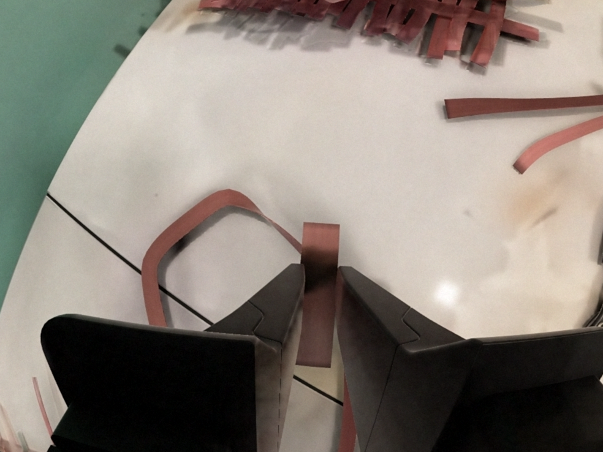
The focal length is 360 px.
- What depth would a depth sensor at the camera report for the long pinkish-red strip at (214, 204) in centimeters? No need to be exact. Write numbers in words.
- Eighteen centimetres
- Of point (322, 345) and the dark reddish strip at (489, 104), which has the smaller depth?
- Point (322, 345)
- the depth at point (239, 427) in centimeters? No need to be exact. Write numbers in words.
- Four centimetres
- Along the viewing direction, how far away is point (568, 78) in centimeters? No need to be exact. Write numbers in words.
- Seventeen centimetres
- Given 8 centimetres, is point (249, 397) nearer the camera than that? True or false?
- True
